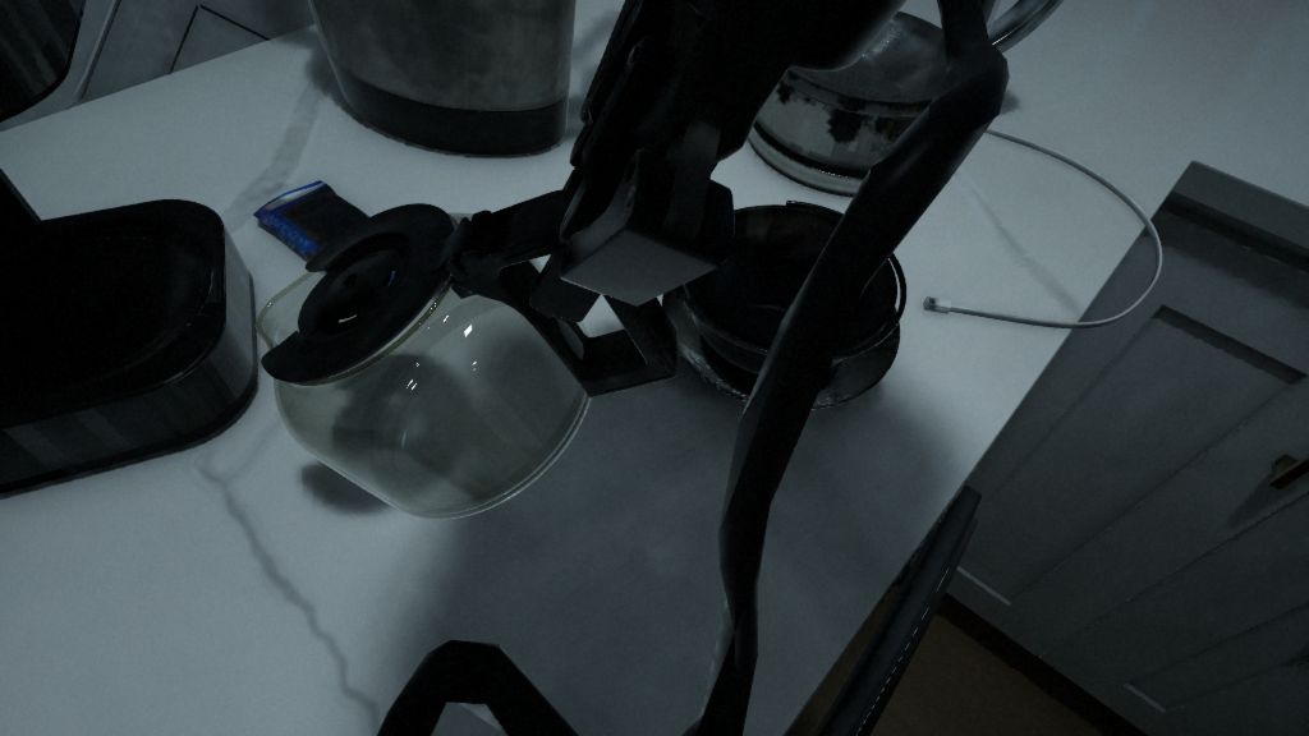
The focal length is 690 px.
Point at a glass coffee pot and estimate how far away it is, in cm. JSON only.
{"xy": [362, 353], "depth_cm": 24.3}
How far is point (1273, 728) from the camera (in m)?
0.860
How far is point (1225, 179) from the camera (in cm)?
54.7
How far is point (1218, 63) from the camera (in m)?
0.659
